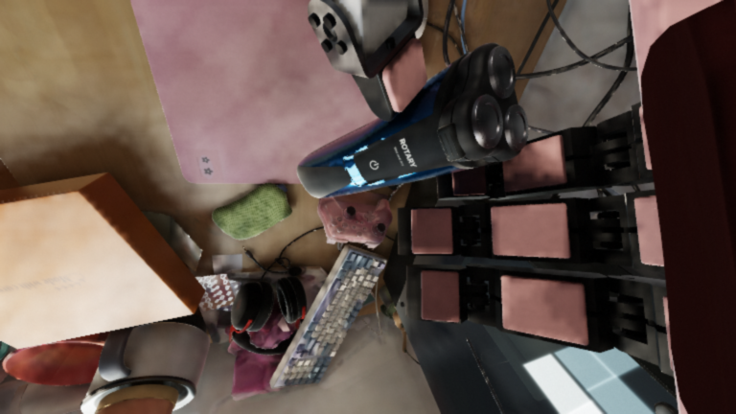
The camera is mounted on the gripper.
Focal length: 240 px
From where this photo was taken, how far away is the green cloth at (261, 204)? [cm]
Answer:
43.1
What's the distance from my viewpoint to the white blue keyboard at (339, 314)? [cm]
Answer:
59.8
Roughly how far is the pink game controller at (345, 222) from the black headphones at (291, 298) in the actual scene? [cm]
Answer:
22.0
